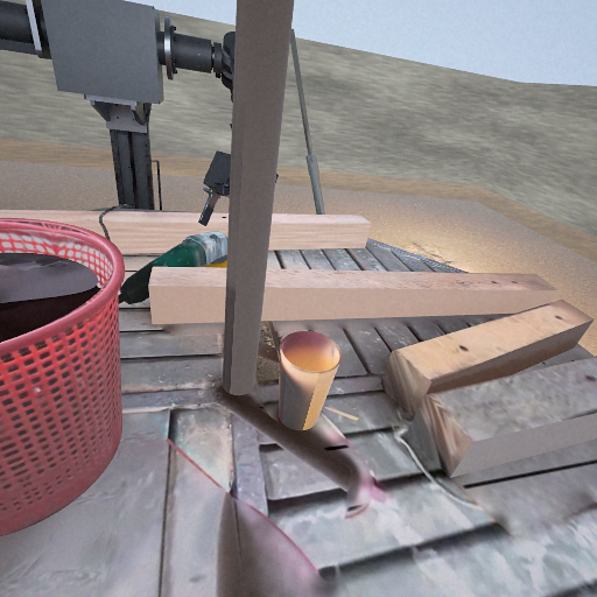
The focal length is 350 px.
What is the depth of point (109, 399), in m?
0.361
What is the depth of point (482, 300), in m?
0.803
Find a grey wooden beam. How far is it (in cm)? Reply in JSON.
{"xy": [514, 423], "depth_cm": 44.7}
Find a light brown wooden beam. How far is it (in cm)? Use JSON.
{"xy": [520, 350], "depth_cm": 60.2}
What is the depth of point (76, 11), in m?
0.969
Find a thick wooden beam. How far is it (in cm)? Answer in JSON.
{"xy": [482, 290], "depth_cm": 78.7}
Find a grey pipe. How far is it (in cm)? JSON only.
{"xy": [315, 182], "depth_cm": 133.1}
